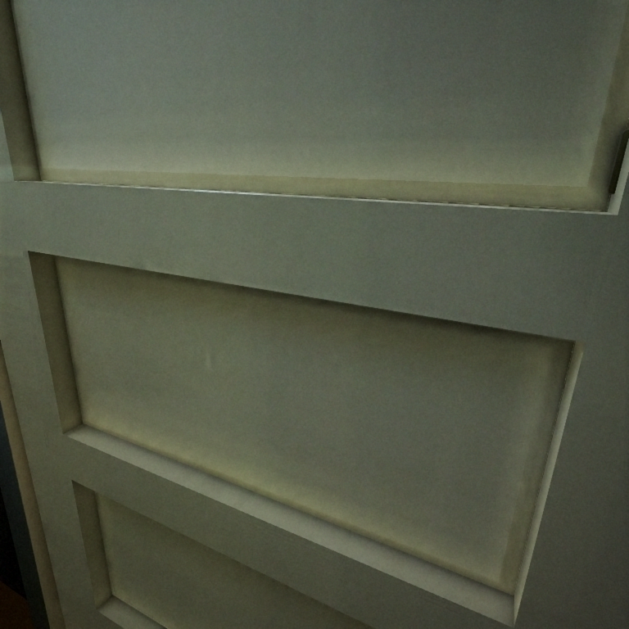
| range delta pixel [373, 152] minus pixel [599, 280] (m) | 0.067 |
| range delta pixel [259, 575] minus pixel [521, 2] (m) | 0.284 |
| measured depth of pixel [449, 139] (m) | 0.315 |
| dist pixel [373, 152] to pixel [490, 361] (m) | 0.202 |
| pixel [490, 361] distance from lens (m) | 0.347 |
